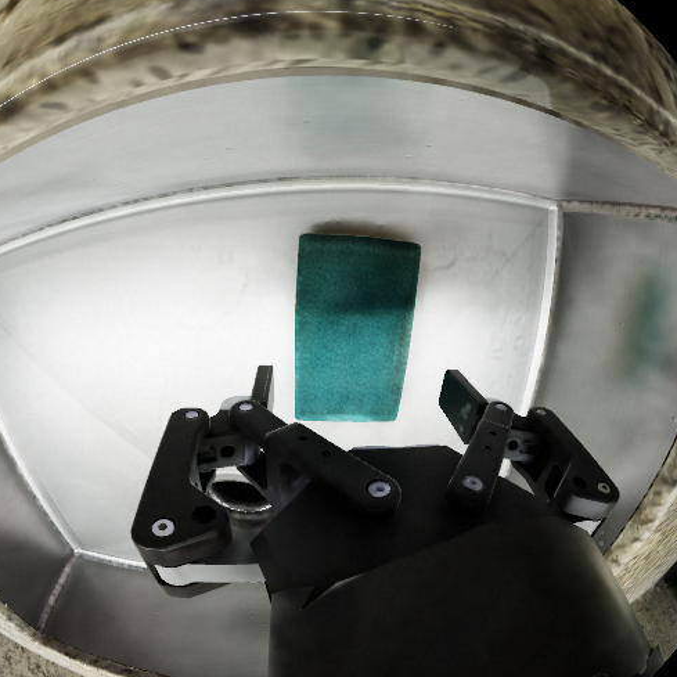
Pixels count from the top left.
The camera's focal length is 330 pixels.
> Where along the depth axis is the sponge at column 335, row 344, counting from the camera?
about 7.6 inches
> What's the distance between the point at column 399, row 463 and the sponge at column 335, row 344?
about 4.4 inches
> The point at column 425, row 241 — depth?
about 7.8 inches
